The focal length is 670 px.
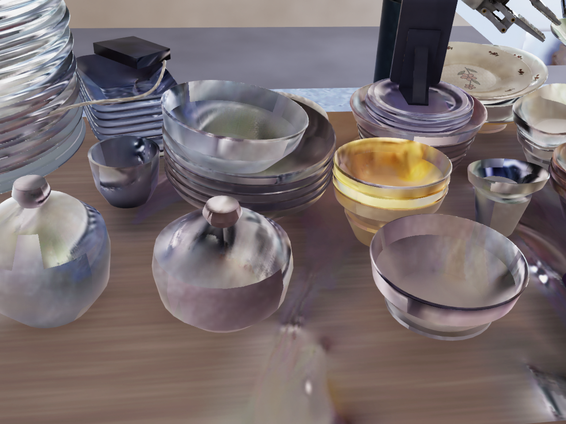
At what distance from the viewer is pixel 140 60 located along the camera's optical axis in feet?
3.187

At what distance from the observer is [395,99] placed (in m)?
0.957

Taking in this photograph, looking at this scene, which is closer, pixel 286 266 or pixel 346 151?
pixel 286 266

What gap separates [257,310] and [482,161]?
385 mm

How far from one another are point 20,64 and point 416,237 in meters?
0.514

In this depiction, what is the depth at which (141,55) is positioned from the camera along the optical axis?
97.5 centimetres

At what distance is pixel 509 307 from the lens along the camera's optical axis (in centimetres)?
64.1

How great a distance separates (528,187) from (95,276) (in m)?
0.490

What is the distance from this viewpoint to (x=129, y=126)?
0.949 metres

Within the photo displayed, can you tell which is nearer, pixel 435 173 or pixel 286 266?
pixel 286 266

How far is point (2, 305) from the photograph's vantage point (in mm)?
634

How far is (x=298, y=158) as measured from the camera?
0.834m

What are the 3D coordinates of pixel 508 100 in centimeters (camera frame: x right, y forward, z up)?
(35.2, 104.3, 17.5)

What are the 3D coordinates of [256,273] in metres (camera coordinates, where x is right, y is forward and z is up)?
(-0.025, 0.625, -0.058)

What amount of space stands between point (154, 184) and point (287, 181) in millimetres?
198

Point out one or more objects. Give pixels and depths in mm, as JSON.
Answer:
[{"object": "lidded pot", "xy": [70, 260], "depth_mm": 619}, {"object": "small round container", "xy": [135, 183], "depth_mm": 831}, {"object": "beige cable", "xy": [89, 103], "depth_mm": 846}, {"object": "glass bowl", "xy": [190, 111], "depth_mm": 837}, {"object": "big bowl", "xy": [412, 254], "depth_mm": 747}, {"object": "yellow bowls", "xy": [379, 177], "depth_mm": 830}]

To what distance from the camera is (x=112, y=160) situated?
88.6 cm

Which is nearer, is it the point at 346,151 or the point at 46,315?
the point at 46,315
